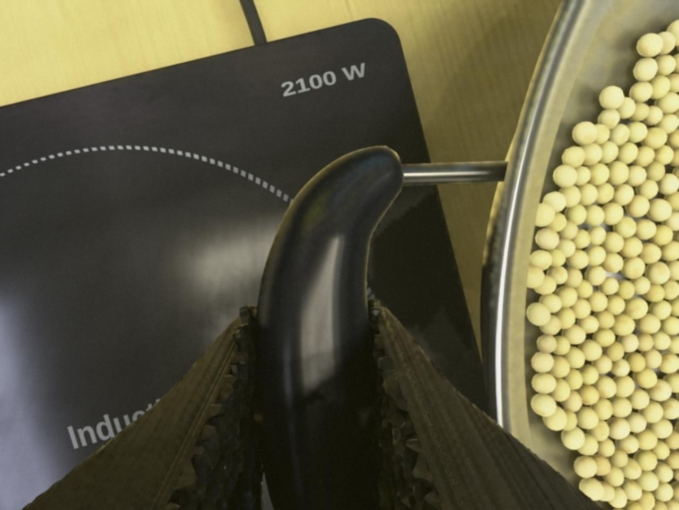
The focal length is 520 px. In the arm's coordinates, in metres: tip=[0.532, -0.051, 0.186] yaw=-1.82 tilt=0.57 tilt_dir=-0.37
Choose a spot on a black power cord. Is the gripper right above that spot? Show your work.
Black power cord: pixel (246, 5)
Spot straight below the gripper: (299, 277)
Offset right in the picture: about -0.019 m
Offset up in the picture: about 0.111 m
Picture right, in the arm's axes = (cos(yaw), sin(yaw)) = (cos(-1.82), sin(-1.82)) = (-0.247, -0.969)
Picture up, in the arm's axes = (-sin(yaw), cos(yaw)) = (0.969, -0.247)
Move = offset right * picture right + offset up * picture up = -0.019 * (-0.247, -0.969) + 0.111 * (0.969, -0.247) = (0.112, -0.009) m
New position = tip + move = (0.532, -0.051) + (0.112, -0.009) = (0.644, -0.060) m
Length of the move = sqrt(0.112^2 + (-0.009)^2) = 0.112 m
Lined up (within 0.02 m)? 0.112 >= 0.02, so no
